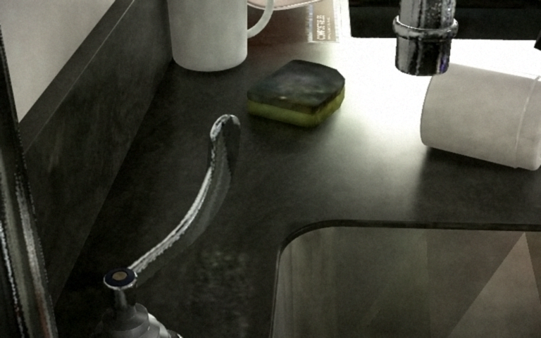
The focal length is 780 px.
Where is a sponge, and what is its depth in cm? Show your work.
Position in the image: (308, 93)
Edges: (258, 82), (342, 102)
Apparent span = √((342 - 258)² + (102 - 82)²) = 86 px
Actual span ≈ 7.5 cm
Distance = focal length × actual span / apparent span = 780 × 7.5 / 86 = 68.0 cm
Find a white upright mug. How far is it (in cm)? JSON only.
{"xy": [206, 22], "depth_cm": 72.4}
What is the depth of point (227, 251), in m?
0.49
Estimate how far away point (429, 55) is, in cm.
24.2
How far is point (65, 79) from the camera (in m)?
0.48
